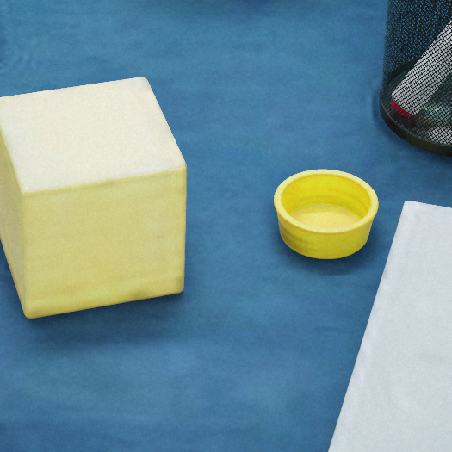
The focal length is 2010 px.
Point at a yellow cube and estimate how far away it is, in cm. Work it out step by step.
Pixel: (69, 192)
Edges: (75, 86), (106, 305)
Span in pixels = sqrt((106 - 75)^2 + (305 - 86)^2) = 221 px
True span: about 9.8 cm
Distance from the camera = focal length * true span / span in pixels = 2010 * 9.8 / 221 = 89.1 cm
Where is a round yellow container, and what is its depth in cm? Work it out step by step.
Pixel: (334, 206)
Edges: (277, 214), (375, 214)
Span in pixels = 375 - 277 = 98 px
True span: about 4.4 cm
Distance from the camera = focal length * true span / span in pixels = 2010 * 4.4 / 98 = 90.2 cm
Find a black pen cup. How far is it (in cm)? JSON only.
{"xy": [430, 130], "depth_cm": 99.2}
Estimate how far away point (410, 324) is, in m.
0.783
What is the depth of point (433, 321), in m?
0.784
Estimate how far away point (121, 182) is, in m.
0.849
